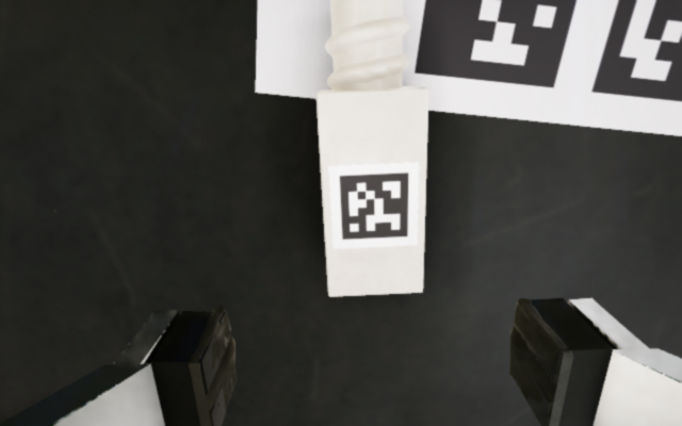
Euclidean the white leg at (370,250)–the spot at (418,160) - 3 centimeters.
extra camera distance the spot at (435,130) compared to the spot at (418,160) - 3 centimeters.
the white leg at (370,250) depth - 12 centimeters.
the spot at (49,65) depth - 13 centimeters.
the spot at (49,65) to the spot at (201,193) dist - 6 centimeters.
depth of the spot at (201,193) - 14 centimeters.
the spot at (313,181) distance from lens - 14 centimeters.
